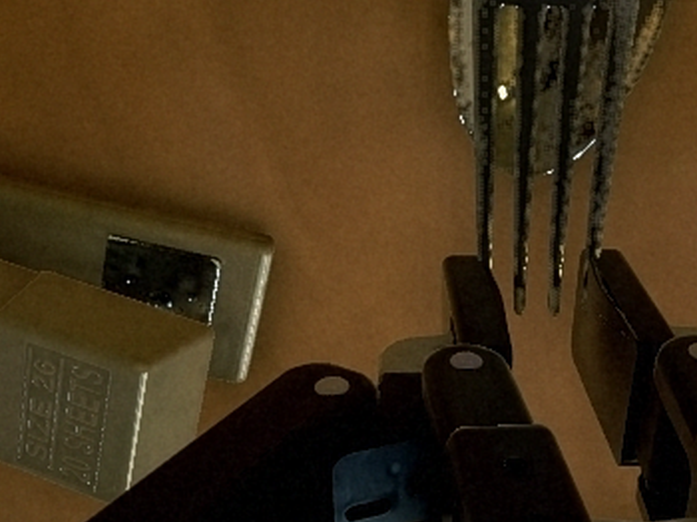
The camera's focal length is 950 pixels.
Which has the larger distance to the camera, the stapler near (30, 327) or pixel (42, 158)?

Pixel (42, 158).

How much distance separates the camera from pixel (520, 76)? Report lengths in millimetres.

157 millimetres.

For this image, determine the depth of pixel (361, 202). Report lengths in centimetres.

20.8 centimetres.

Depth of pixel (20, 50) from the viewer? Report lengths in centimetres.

19.8 centimetres.

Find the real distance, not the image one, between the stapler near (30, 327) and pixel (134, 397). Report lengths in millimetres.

21 millimetres.

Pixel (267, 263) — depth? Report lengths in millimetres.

209 millimetres.

